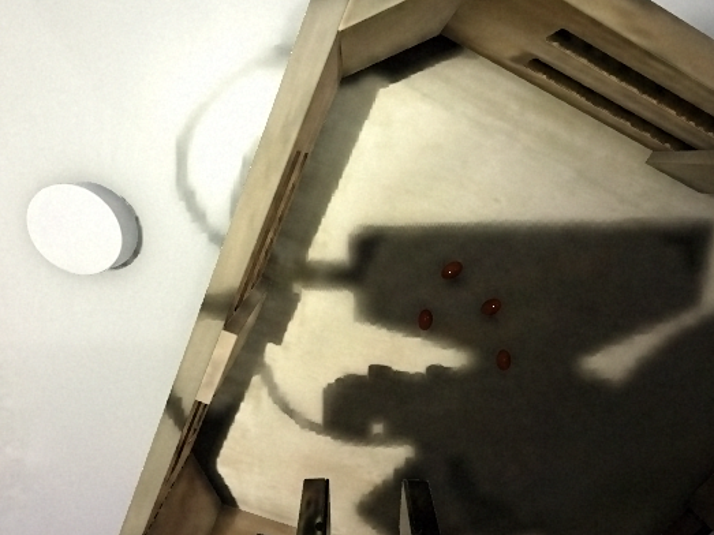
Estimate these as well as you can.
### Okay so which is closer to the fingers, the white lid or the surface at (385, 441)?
The surface at (385, 441)

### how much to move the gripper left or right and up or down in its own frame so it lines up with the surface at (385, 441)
Right: 16 mm / down: 52 mm

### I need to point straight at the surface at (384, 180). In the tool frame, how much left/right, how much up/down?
Right: 10 mm / up: 87 mm

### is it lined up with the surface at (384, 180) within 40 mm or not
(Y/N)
N

